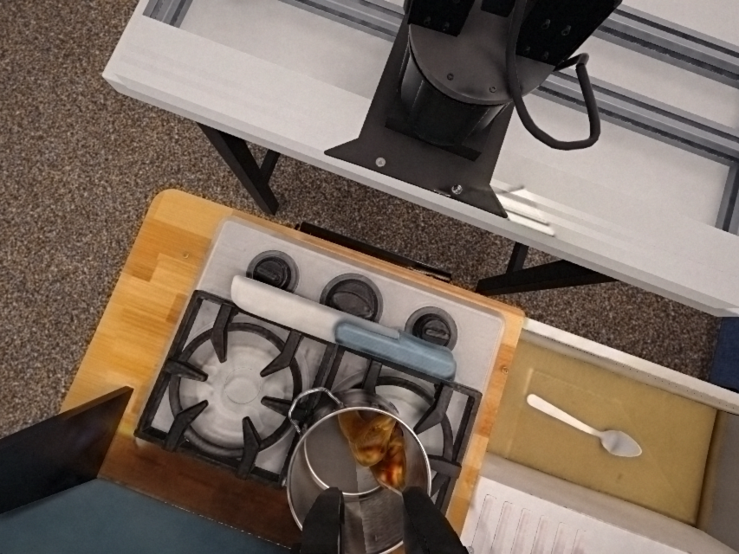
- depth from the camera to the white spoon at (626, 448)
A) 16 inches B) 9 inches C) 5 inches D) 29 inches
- A)
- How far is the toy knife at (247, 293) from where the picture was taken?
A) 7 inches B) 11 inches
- B)
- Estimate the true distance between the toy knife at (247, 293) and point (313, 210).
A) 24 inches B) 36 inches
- A)
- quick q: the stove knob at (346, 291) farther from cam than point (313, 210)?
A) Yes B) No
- B)
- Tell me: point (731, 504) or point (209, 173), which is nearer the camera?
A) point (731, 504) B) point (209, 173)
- A)
